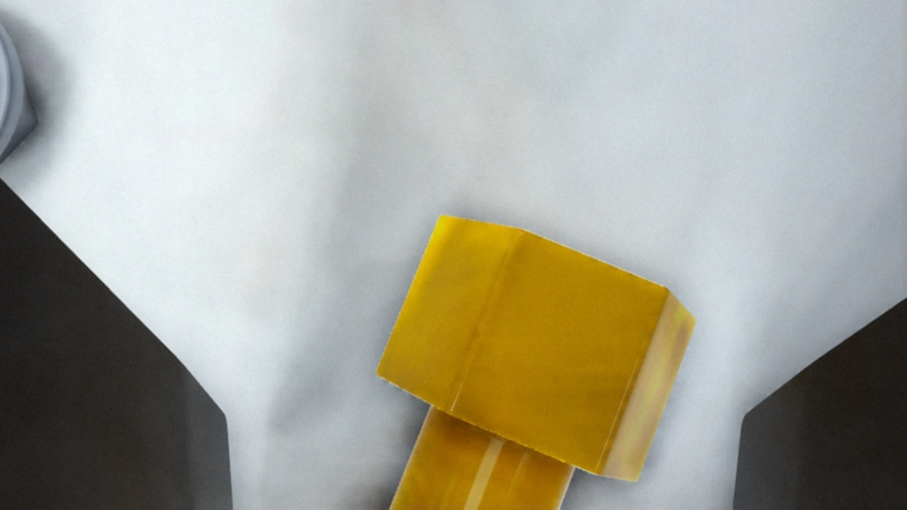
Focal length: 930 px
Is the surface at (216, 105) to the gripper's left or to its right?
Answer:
Left.
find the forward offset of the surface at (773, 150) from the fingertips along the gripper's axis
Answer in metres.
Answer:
0.025 m.
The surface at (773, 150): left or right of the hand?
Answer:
Right.
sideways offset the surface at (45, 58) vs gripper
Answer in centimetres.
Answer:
Left 5.1 cm.
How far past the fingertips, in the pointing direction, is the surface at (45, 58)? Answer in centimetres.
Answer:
2.7 cm.
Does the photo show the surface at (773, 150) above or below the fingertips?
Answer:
Above.
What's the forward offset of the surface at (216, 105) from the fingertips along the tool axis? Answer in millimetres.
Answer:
26 mm.
